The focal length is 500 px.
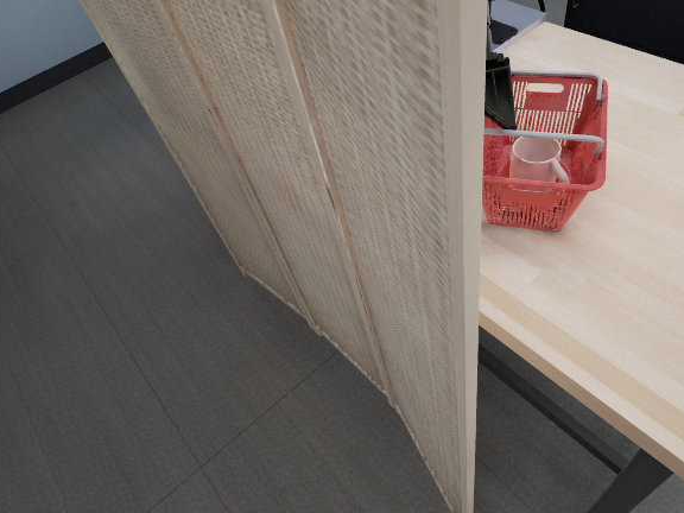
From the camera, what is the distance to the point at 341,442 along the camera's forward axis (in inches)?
58.01

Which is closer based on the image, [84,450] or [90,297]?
[84,450]

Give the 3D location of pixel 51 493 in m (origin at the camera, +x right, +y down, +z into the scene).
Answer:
(-0.868, 0.711, 1.561)

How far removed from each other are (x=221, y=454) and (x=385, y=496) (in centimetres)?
51.0

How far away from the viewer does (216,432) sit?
157.2 centimetres

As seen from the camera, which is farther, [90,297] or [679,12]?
[90,297]

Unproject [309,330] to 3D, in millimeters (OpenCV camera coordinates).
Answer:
(-110, 255, 1734)

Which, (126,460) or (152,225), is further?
(152,225)

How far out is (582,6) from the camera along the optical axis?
1.371 metres

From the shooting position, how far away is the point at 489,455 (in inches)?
53.73

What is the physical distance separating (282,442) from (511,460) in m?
0.661

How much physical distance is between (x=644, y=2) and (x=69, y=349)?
83.42 inches

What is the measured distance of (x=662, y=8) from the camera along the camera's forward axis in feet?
3.964

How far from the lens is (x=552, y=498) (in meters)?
1.269

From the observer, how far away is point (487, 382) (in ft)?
4.894

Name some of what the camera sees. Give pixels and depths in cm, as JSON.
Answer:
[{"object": "red basket", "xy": [587, 137], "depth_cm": 67.3}]

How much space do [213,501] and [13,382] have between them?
923 millimetres

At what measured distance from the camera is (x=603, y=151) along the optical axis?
0.736 metres
